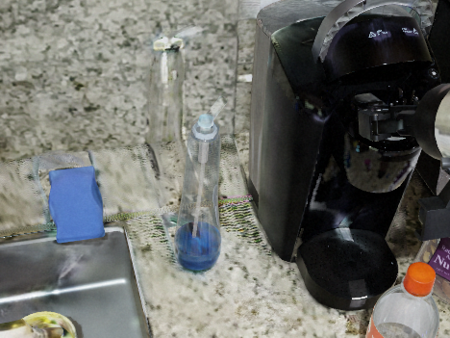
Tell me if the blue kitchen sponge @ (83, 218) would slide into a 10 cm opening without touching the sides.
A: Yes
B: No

A

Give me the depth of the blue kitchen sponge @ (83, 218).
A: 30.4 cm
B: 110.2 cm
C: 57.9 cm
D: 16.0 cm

B

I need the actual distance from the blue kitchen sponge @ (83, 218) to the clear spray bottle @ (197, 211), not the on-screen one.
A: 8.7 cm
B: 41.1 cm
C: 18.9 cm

C

